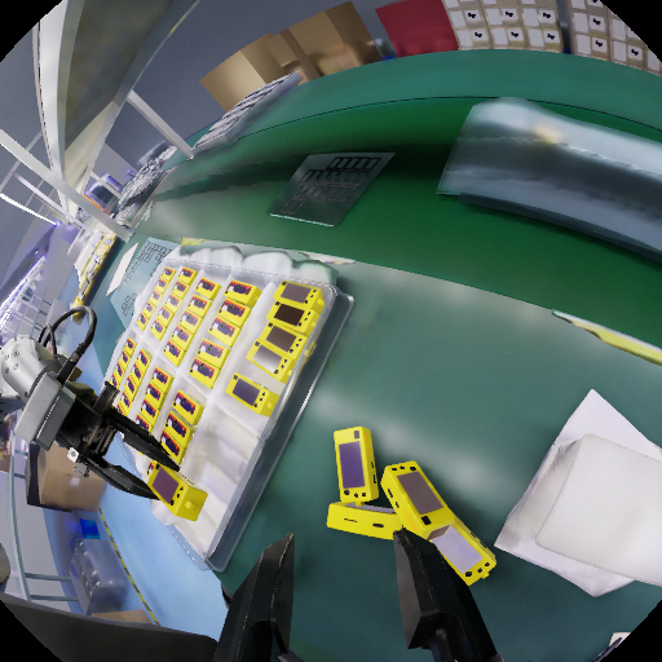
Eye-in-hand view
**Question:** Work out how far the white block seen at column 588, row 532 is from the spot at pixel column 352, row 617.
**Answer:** Around 20.0 centimeters.

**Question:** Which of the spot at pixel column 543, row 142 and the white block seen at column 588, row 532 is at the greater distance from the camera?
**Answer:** The spot at pixel column 543, row 142.

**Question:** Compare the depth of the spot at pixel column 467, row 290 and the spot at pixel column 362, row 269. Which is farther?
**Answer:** The spot at pixel column 362, row 269.

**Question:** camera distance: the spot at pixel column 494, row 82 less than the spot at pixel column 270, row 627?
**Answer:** Nope.

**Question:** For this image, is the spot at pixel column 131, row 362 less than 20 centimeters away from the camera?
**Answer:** Nope.

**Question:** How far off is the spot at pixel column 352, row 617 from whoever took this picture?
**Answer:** Around 16.6 centimeters.

